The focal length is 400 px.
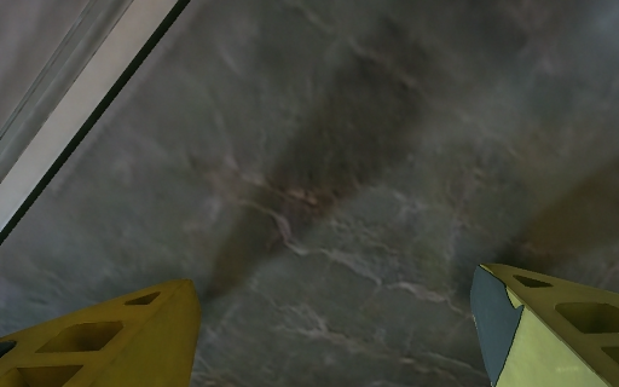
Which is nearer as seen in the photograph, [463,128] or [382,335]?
[463,128]

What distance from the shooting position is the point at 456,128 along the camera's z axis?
83 mm

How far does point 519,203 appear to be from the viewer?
0.292 feet

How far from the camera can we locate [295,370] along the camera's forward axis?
109 mm

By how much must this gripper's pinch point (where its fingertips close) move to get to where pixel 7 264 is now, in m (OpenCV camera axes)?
(-0.081, -0.005, 0.002)

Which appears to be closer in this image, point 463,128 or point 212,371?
point 463,128

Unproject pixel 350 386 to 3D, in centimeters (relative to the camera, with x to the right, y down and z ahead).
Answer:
(1.1, 5.4, 11.1)

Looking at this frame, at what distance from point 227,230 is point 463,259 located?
0.185ft

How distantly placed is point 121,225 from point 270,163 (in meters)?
0.039

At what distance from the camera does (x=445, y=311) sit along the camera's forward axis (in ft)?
0.330

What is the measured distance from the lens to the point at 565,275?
0.096 m

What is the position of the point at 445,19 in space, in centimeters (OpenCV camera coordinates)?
(2.6, -3.3, 7.6)

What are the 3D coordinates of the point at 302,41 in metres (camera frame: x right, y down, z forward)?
(-0.001, -0.030, 0.078)

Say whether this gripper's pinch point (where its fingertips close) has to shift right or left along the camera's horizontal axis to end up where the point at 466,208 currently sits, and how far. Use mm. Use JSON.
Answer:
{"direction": "right", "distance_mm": 30}

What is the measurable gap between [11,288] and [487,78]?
4.85 inches

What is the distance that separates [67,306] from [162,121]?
0.058m

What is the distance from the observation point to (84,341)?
7.6cm

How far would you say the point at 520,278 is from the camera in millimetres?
83

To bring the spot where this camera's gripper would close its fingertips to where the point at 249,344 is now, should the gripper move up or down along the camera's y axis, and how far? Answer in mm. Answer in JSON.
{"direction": "down", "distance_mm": 17}

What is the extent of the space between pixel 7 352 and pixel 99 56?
96mm

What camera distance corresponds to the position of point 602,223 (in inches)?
3.55

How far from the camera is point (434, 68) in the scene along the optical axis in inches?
3.11

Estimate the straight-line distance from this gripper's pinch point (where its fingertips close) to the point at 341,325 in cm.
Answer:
1.3
